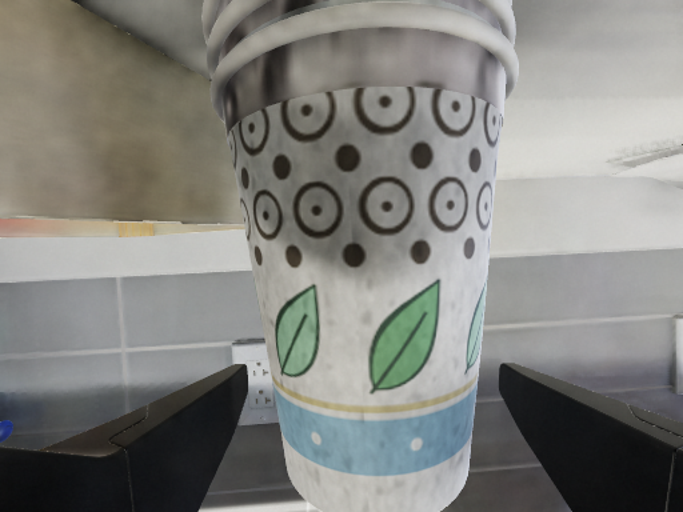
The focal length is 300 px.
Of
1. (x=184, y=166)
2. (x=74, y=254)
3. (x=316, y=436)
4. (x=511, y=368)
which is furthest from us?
(x=74, y=254)

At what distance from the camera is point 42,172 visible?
3.14 inches

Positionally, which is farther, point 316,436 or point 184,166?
point 184,166

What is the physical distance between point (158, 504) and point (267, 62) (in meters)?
0.093

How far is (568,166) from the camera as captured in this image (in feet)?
1.126

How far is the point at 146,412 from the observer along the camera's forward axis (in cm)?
6.8

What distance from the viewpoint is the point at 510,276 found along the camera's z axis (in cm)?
43.1

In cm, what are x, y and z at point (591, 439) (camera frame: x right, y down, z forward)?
(5.6, 4.1, 6.8)

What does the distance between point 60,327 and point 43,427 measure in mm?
137

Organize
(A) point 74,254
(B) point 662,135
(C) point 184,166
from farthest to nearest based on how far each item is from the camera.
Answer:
(A) point 74,254 > (B) point 662,135 > (C) point 184,166

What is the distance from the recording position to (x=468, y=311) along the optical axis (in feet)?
0.244

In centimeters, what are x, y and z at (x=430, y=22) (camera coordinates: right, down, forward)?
(1.6, -4.3, 5.6)

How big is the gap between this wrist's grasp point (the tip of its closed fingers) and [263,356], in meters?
0.339

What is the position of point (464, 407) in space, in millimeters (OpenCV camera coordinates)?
(32, 39, 79)

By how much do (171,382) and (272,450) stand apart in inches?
6.61

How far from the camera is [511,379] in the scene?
96mm

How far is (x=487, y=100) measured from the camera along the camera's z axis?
68 millimetres

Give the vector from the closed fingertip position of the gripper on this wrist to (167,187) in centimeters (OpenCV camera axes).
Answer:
(-7.5, -6.8, 0.7)

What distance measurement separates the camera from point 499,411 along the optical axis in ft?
1.441

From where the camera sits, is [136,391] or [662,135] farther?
[136,391]

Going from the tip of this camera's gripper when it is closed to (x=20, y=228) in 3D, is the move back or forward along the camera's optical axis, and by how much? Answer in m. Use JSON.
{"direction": "forward", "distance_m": 0.064}

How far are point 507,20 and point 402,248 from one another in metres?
0.059

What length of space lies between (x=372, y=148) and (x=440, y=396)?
59 millimetres

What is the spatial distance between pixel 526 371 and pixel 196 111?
0.501ft

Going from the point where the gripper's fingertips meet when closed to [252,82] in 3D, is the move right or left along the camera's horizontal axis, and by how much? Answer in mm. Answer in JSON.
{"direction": "left", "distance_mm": 30}

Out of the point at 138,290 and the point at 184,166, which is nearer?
the point at 184,166

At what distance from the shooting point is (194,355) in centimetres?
41.2
